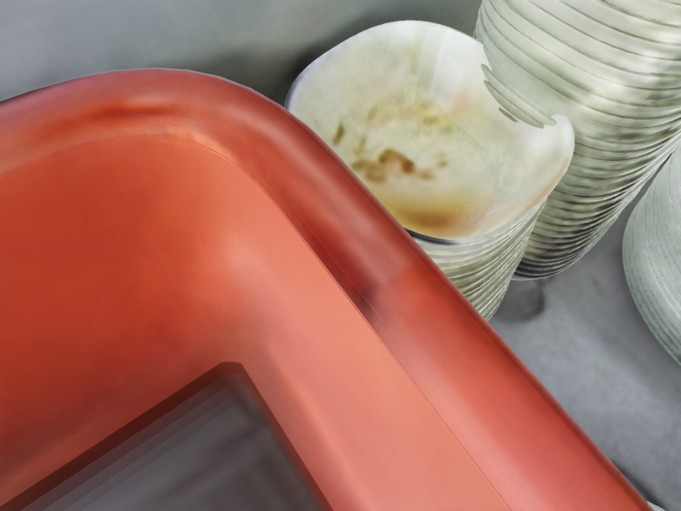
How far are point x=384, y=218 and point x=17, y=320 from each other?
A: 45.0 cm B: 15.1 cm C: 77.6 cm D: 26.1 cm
B
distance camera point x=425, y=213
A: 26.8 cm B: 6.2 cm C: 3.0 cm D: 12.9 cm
A
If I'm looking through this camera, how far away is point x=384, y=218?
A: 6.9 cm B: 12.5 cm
B
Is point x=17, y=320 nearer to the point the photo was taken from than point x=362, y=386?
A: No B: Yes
A
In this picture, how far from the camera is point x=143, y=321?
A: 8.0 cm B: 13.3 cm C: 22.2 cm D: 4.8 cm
C
